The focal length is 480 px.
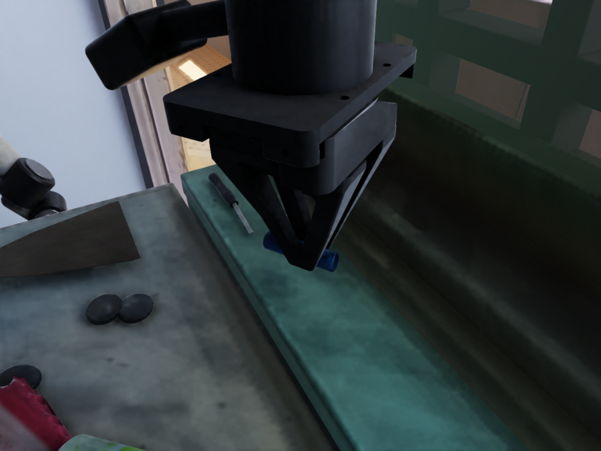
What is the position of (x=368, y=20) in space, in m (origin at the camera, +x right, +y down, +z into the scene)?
(0.024, -0.073, 0.171)

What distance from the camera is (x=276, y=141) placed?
156 mm

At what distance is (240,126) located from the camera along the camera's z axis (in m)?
0.161

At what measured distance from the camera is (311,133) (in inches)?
5.91

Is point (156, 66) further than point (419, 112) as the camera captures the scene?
No

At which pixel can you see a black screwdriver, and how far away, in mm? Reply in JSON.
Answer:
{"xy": [228, 197], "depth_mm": 327}

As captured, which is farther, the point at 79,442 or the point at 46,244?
the point at 46,244

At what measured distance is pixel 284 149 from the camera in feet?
0.512

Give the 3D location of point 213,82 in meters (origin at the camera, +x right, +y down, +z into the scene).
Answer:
(-0.034, -0.056, 0.187)

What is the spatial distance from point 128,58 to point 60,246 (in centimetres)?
15.7

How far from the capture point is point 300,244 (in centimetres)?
24.3

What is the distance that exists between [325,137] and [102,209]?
248 millimetres

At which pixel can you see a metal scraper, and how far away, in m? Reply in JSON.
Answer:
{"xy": [93, 244], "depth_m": 0.316}

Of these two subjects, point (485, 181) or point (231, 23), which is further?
point (485, 181)

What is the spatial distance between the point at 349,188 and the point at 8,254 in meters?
0.243

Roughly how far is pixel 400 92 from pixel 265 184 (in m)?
0.132

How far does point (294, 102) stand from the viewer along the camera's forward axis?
168mm

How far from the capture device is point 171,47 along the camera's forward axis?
0.217 meters

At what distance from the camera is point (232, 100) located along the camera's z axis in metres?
0.172
